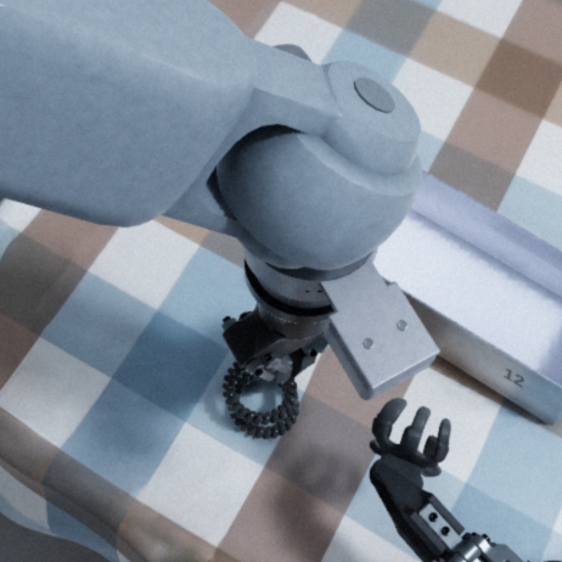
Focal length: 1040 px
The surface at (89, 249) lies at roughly 83.3cm from the camera.
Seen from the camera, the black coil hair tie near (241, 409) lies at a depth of 75.8cm.
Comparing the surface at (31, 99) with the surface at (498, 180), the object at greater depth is the surface at (498, 180).
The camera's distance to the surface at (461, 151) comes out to 89.2cm.
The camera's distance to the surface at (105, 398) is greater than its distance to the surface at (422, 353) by 25.8cm.
